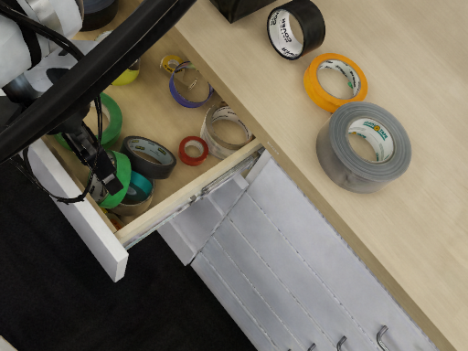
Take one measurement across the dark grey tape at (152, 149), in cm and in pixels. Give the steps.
Real span ≈ 9.2 cm
Opposite edges: (121, 144), (172, 170)
Span in pixels = √((172 − 121)² + (170 − 144)²) = 57 px
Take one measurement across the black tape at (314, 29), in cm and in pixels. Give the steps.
Real span ≈ 9.8 cm
Opposite edges: (270, 41), (322, 15)
Span in pixels = √((322 − 270)² + (41 − 15)²) = 58 px
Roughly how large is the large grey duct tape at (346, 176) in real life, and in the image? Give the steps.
Real span ≈ 14.9 cm
Opposite edges: (326, 174), (398, 120)
Span in pixels = √((398 − 326)² + (174 − 120)²) = 90 px
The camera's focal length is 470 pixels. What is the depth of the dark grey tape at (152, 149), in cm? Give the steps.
Distance from the camera = focal length × real span / span in pixels = 470 × 9.2 / 57 = 75.9 cm
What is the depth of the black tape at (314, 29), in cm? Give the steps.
Distance from the camera = focal length × real span / span in pixels = 470 × 9.8 / 58 = 79.4 cm
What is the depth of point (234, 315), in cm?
134.0
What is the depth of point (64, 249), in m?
1.44
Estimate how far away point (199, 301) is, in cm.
148.0
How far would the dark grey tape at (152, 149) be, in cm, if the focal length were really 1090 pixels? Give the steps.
Distance from the camera = focal length × real span / span in pixels = 1090 × 9.2 / 57 = 175.9 cm
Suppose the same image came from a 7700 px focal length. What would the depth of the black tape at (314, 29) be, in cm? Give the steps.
Distance from the camera = focal length × real span / span in pixels = 7700 × 9.8 / 58 = 1301.0 cm
